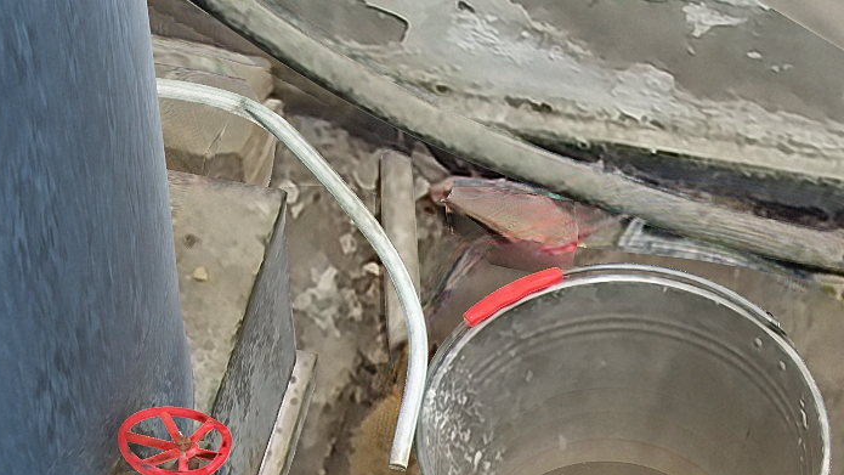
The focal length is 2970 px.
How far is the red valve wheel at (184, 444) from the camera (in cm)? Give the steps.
Actual size ≈ 7.7 cm
Edge pixels: (119, 444), (231, 444)
Size in the image = 231 - 119 = 112 px
Distance = focal length * actual size / size in the image = 2970 * 7.7 / 112 = 204.2 cm
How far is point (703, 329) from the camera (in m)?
2.528
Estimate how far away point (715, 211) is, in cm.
284.9
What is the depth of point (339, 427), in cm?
281.0
